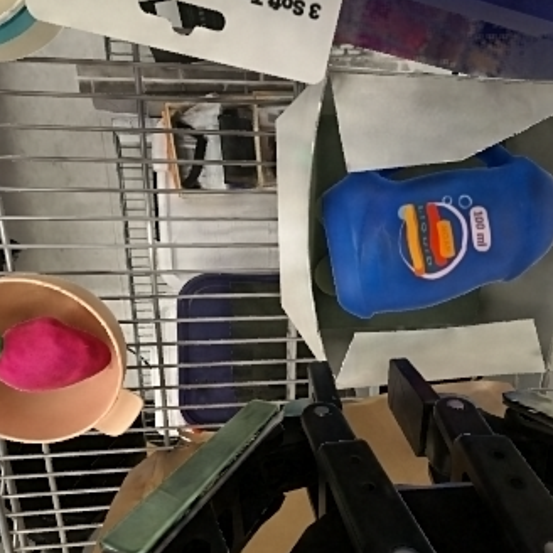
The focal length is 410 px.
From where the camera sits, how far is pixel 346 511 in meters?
0.07

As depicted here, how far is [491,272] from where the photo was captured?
182mm

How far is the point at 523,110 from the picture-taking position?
183 mm

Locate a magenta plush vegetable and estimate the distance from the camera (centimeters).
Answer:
(27, 356), 26.0 centimeters

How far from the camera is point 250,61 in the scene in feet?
0.50

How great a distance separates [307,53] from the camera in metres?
0.15

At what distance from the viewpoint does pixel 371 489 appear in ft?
0.26

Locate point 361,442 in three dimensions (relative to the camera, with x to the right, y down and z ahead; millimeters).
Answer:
(21, 42, 93)

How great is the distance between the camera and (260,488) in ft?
0.36

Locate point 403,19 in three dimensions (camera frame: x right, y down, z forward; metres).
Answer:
(0.068, -0.132, 0.240)

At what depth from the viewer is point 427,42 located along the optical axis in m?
0.27
